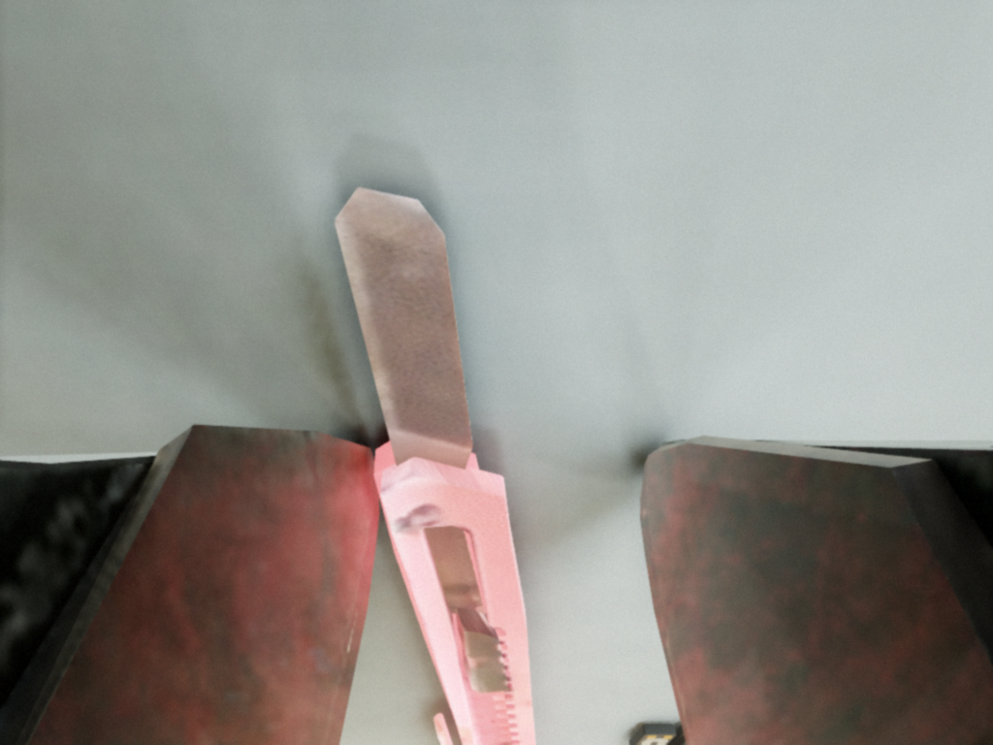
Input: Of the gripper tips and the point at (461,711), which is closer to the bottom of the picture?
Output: the point at (461,711)
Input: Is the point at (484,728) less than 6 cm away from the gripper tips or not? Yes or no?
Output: no
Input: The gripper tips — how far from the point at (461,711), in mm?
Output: 74 mm
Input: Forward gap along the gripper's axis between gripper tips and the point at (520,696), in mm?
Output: 6 mm
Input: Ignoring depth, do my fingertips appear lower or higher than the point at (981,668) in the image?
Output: higher
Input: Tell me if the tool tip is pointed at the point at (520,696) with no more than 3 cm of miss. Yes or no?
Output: no
